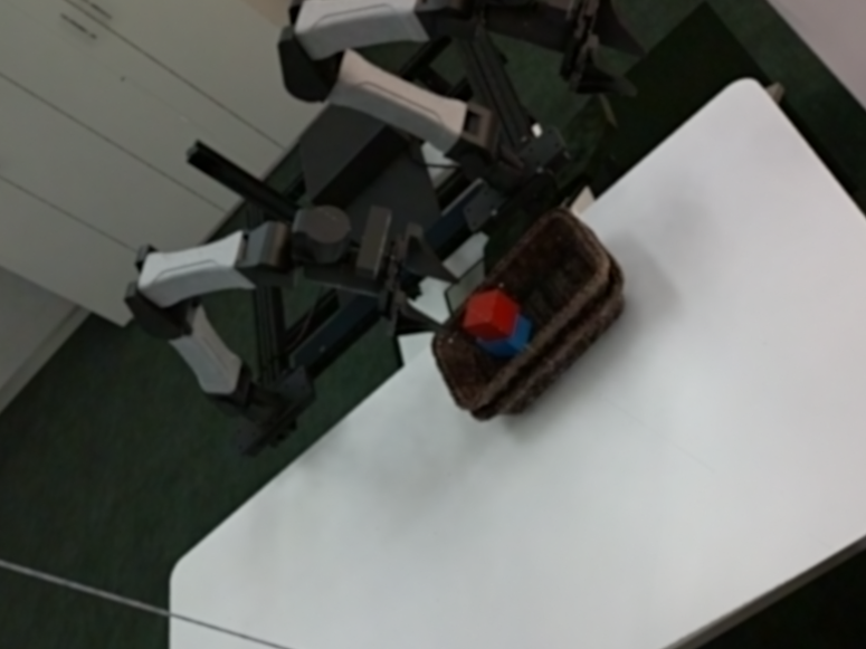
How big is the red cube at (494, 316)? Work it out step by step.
Actual size ≈ 7.0 cm
Edge pixels: (467, 311), (516, 321)
Apparent size = √((516 − 467)² + (321 − 311)²) = 50 px
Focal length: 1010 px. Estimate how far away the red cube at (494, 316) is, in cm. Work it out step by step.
Distance from the camera = focal length × actual size / apparent size = 1010 × 7.0 / 50 = 141.4 cm
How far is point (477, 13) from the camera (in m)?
1.250
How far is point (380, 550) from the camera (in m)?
1.575
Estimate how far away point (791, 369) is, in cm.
117.8
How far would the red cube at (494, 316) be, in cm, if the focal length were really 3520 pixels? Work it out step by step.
Distance from the camera = focal length × actual size / apparent size = 3520 × 7.0 / 50 = 492.8 cm
